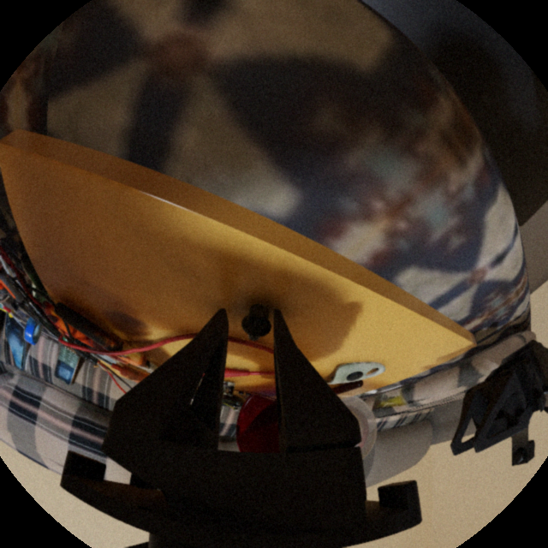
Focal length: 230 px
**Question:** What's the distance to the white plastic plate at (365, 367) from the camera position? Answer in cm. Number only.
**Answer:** 19.3

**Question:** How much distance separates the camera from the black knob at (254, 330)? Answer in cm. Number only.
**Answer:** 11.2

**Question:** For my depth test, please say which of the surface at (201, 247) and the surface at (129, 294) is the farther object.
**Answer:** surface at (129, 294)

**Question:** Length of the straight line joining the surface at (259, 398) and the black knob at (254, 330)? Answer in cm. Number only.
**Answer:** 26.1

